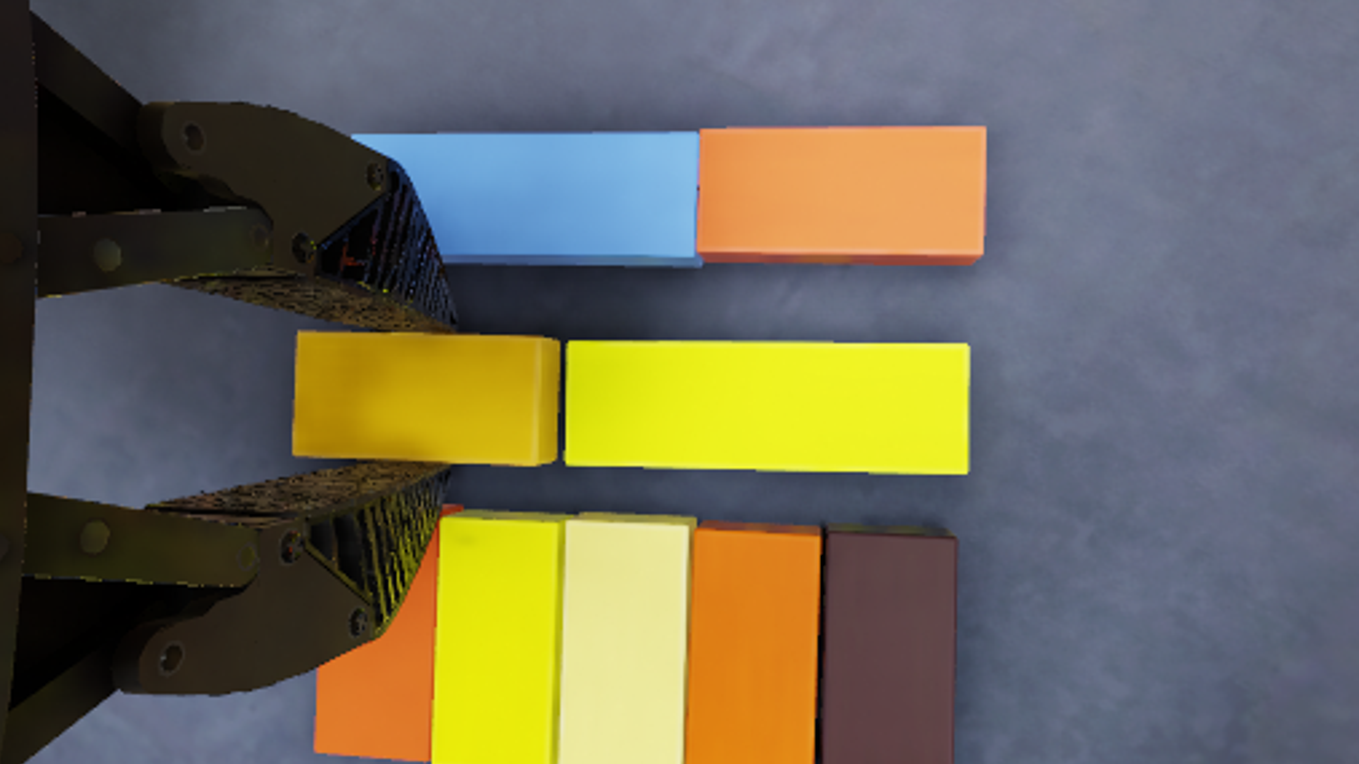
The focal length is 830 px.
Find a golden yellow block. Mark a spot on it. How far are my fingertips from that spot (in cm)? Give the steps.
Where the fingertips would meet: at (434, 397), depth ~ 19.6 cm
Golden yellow block: at (414, 419), depth ~ 18.4 cm
Forward = object depth - fingertip depth = 18.4 - 19.6 = -1.2 cm
Right of the fingertips ~ 0.0 cm
Down from the fingertips ~ 0.5 cm
Total distance = sqrt(forward**2 + right**2 + down**2) = sqrt((-1.2)**2 + 0.0**2 + 0.5**2) = 1.3 cm
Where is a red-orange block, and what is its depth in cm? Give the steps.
Location: (918, 175)
Edges: (696, 195), (983, 195)
Size in the image = 983 - 696 = 287 px
Physical size ~ 6.3 cm
Depth = focal length * physical size / size in the image = 830 * 6.3 / 287 = 18.2 cm
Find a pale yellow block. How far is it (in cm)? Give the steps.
Location: (609, 668)
Edges: (563, 644), (688, 649)
Size in the image = sqrt((688 - 563)**2 + (649 - 644)**2) = 125 px
Physical size ~ 2.9 cm
Depth = focal length * physical size / size in the image = 830 * 2.9 / 125 = 19.3 cm
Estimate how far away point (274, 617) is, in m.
0.12
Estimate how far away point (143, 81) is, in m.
0.22
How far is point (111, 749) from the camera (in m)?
0.21
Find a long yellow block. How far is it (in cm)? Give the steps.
Location: (658, 403)
Edges: (565, 405), (967, 409)
Size in the image = sqrt((967 - 565)**2 + (409 - 405)**2) = 402 px
Physical size ~ 8.9 cm
Depth = focal length * physical size / size in the image = 830 * 8.9 / 402 = 18.4 cm
